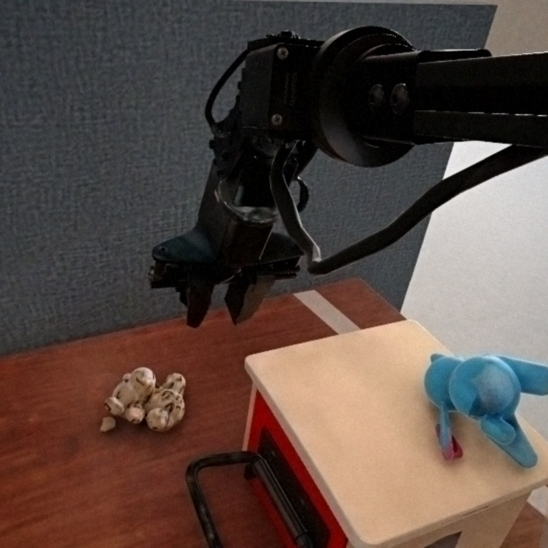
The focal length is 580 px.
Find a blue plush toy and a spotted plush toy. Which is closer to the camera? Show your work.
Blue plush toy: at (492, 381), depth ≈ 33.1 cm
Spotted plush toy: at (157, 401), depth ≈ 46.0 cm
Depths: 33.1 < 46.0
Answer: blue plush toy
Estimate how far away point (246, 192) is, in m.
0.30
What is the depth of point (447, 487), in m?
0.33
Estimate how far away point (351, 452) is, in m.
0.34
